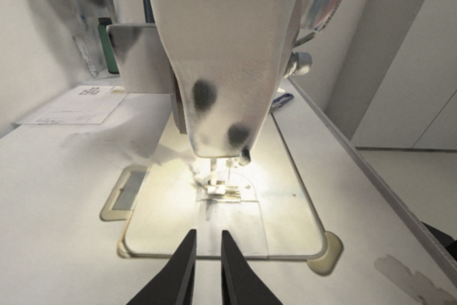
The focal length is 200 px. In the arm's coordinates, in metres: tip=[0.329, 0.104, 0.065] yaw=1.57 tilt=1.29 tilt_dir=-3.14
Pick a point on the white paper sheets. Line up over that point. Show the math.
White paper sheets: pixel (73, 105)
Where the gripper would land: (209, 285)
Offset right in the image ≈ -0.255 m
Offset up in the image ≈ 0.281 m
Image right, in the arm's axes = (cos(yaw), sin(yaw)) = (cos(1.57), sin(1.57)) = (0.001, 1.000)
Image up, in the arm's axes = (-sin(yaw), cos(yaw)) = (-1.000, 0.001)
Move = offset right × image right + offset up × image up = -0.255 × (0.001, 1.000) + 0.281 × (-1.000, 0.001) = (-0.281, -0.255) m
Goal = tip + move = (0.329, 0.104) + (-0.281, -0.255) = (0.048, -0.151) m
Distance to move = √((-0.281)² + (-0.255)²) = 0.379 m
Lined up already (within 0.02 m)? 0.379 ≥ 0.02, so no
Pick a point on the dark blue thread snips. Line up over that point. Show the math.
Dark blue thread snips: pixel (274, 102)
Where the gripper would land: (209, 285)
Offset right in the image ≈ 0.112 m
Offset up in the image ≈ 0.298 m
Image right, in the arm's axes = (cos(yaw), sin(yaw)) = (cos(1.57), sin(1.57)) = (0.001, 1.000)
Image up, in the arm's axes = (-sin(yaw), cos(yaw)) = (-1.000, 0.001)
Move = offset right × image right + offset up × image up = 0.112 × (0.001, 1.000) + 0.298 × (-1.000, 0.001) = (-0.298, 0.112) m
Goal = tip + move = (0.329, 0.104) + (-0.298, 0.112) = (0.031, 0.216) m
Distance to move = √((-0.298)² + 0.112²) = 0.318 m
Lined up already (within 0.02 m)? 0.318 ≥ 0.02, so no
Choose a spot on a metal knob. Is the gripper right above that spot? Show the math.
Metal knob: pixel (303, 60)
Where the gripper would land: (209, 285)
Offset right in the image ≈ 0.069 m
Offset up in the image ≈ 0.111 m
Image right, in the arm's axes = (cos(yaw), sin(yaw)) = (cos(1.57), sin(1.57)) = (0.001, 1.000)
Image up, in the arm's axes = (-sin(yaw), cos(yaw)) = (-1.000, 0.001)
Move = offset right × image right + offset up × image up = 0.069 × (0.001, 1.000) + 0.111 × (-1.000, 0.001) = (-0.111, 0.069) m
Goal = tip + move = (0.329, 0.104) + (-0.111, 0.069) = (0.218, 0.173) m
Distance to move = √((-0.111)² + 0.069²) = 0.131 m
Lined up (within 0.02 m)? 0.131 ≥ 0.02, so no
